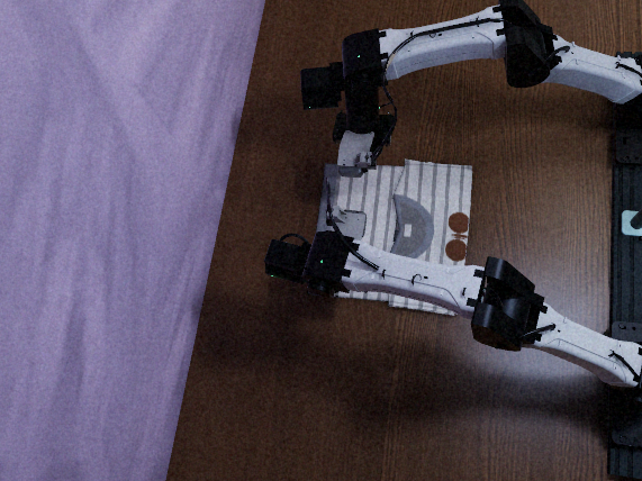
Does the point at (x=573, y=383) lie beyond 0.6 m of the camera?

yes

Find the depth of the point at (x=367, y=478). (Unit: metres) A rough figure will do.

1.10

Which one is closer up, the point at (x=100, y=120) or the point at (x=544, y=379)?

point at (x=100, y=120)

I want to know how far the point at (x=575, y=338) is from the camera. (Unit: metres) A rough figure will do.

0.88

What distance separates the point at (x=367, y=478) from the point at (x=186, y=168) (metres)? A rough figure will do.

0.62

